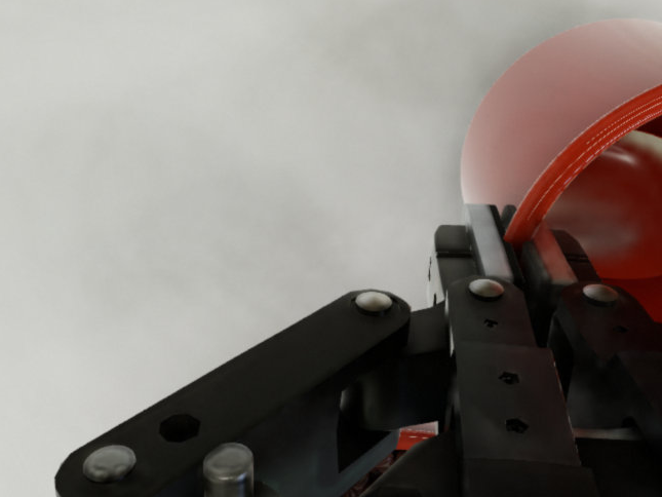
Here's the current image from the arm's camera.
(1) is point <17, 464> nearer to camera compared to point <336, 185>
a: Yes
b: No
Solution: b
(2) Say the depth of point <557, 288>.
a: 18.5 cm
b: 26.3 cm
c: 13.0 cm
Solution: c
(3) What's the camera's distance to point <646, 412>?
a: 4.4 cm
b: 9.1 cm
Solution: b
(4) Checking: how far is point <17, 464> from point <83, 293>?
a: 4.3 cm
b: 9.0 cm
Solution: b
